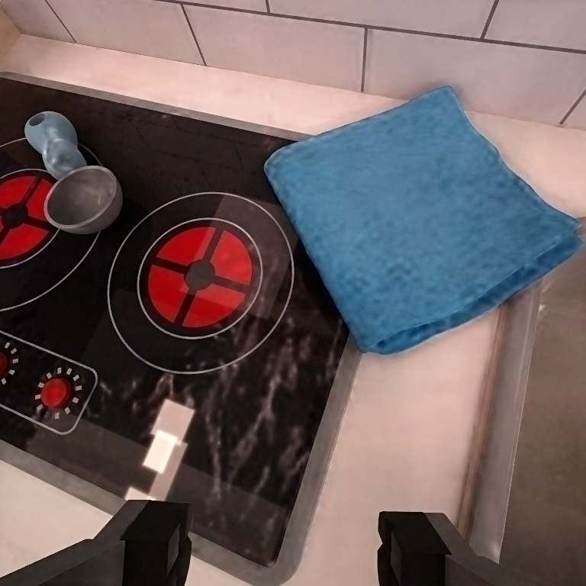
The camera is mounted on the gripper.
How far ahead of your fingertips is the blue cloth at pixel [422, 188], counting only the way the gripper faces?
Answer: 2.6 inches
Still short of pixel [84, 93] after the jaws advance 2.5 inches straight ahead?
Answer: yes
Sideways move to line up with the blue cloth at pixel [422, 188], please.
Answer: 2.4 inches right
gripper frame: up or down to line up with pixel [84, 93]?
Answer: up
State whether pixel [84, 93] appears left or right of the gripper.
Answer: left
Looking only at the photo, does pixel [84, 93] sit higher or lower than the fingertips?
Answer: higher
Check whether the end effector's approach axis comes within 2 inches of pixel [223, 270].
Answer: no
